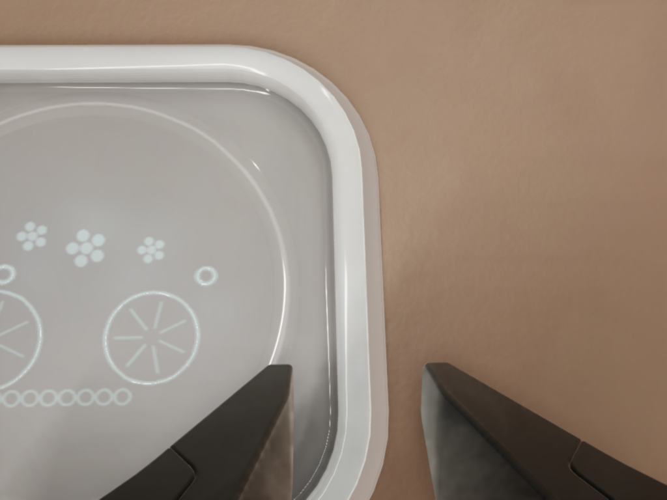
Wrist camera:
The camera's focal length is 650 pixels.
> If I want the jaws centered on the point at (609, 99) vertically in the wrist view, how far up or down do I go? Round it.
About 4 cm up.
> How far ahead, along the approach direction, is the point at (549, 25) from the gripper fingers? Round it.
7 cm in the pointing direction.
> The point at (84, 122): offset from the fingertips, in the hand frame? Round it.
6 cm left, 4 cm up and 5 cm forward, gripper frame.
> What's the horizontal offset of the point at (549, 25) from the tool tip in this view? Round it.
My estimate is 5 cm right.
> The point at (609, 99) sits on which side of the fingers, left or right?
Right, judging by the image.
